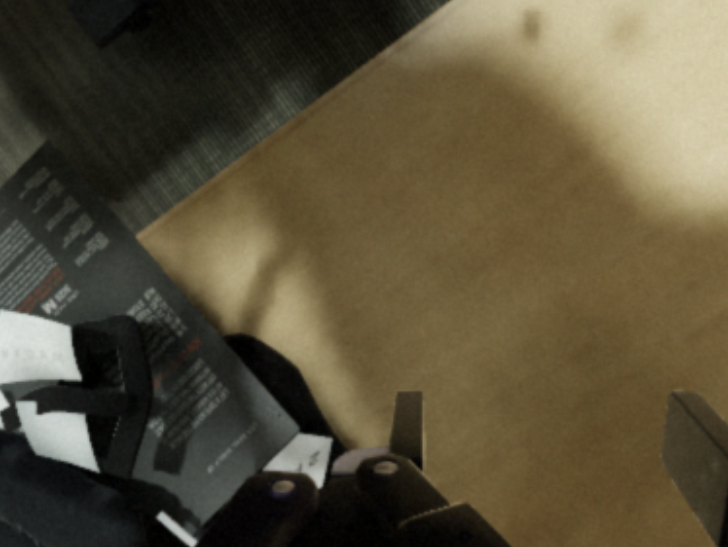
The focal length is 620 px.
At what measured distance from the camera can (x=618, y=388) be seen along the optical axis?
0.227 meters

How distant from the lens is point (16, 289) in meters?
0.267

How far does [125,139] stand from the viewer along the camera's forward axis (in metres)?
1.075

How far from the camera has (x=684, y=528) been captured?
22.6 centimetres

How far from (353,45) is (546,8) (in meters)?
0.815

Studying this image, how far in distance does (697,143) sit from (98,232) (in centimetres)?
22.9

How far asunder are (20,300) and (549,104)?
0.715 feet

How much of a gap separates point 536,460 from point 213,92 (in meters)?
0.928

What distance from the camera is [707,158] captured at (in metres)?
0.215

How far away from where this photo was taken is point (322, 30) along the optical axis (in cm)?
100.2

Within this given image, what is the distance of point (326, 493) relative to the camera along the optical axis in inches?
4.69

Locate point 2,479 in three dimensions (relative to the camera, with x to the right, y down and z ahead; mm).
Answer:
(-123, 73, 228)

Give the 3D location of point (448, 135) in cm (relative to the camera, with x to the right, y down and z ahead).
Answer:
(3.3, -5.0, 23.2)

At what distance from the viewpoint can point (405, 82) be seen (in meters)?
0.234

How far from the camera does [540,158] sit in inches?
8.92

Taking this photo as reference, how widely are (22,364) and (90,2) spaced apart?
0.917 m

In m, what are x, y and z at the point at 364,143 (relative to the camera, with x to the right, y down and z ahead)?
(0.002, -0.048, 0.238)
